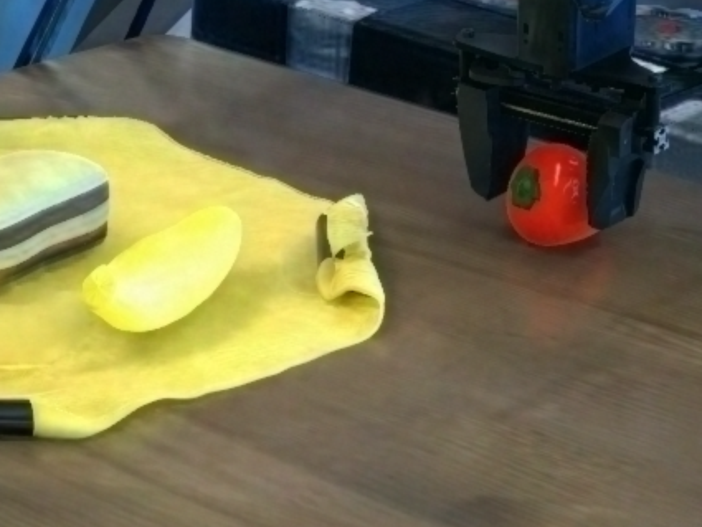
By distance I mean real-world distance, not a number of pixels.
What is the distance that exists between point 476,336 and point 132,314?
132mm

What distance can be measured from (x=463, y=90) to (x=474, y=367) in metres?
0.155

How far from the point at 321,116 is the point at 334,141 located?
0.121 ft

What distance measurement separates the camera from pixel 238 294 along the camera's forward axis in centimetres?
92.8

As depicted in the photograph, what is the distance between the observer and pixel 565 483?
791 mm

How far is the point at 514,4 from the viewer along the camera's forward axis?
122.7cm

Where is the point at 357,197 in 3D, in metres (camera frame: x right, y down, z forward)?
(0.003, -0.027, 1.004)

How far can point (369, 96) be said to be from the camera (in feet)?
3.861

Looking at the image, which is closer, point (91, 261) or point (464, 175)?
point (91, 261)

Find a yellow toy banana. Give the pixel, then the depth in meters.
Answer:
[128,294], 0.854 meters

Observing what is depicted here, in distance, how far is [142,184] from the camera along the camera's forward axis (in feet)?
3.413

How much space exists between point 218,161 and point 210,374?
0.230m

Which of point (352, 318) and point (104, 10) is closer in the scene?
point (352, 318)

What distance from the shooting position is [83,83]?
117.8 cm

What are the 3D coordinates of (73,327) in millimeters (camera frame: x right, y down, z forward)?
(-102, 24, 891)

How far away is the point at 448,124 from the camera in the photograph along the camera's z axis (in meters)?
1.141

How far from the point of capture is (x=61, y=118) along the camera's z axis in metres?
1.090

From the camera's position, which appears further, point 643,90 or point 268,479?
point 643,90
